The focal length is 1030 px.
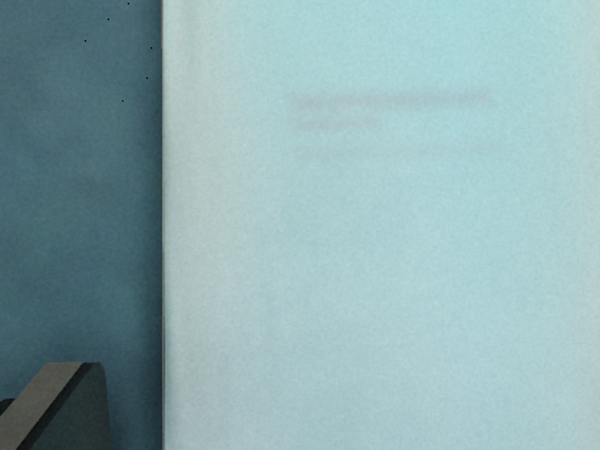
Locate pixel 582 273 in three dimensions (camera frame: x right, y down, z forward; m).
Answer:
(0.041, 0.007, 0.149)

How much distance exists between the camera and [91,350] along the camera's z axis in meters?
0.165

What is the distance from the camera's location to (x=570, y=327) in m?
0.149

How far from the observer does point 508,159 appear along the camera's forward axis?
5.91 inches

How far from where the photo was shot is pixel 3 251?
0.547 ft

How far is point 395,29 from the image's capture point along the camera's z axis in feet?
0.499

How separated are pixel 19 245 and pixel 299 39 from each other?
55 mm

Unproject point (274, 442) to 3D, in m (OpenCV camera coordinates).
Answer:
(-0.003, 0.031, 0.153)

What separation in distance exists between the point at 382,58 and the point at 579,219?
1.49 inches

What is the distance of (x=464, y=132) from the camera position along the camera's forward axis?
0.151m

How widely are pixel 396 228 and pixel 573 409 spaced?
0.037 metres

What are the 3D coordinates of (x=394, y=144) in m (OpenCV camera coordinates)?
(0.014, -0.012, 0.152)

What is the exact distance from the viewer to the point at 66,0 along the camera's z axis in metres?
0.166

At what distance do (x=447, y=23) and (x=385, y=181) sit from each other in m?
0.025

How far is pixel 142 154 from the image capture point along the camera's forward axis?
0.540ft

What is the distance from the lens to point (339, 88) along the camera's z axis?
15.3cm
